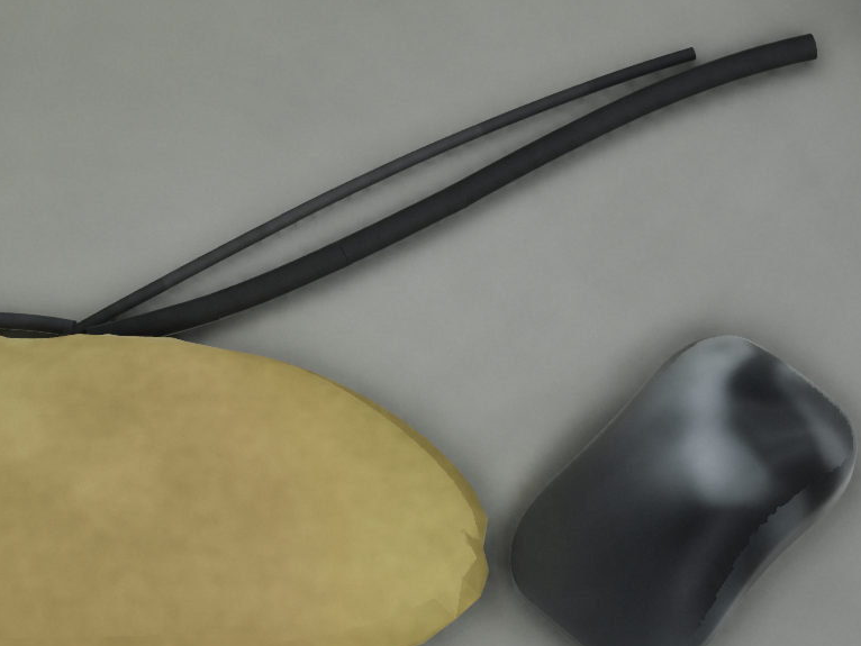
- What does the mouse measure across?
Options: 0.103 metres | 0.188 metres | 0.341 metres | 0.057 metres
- 0.057 metres
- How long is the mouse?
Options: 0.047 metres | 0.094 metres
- 0.094 metres
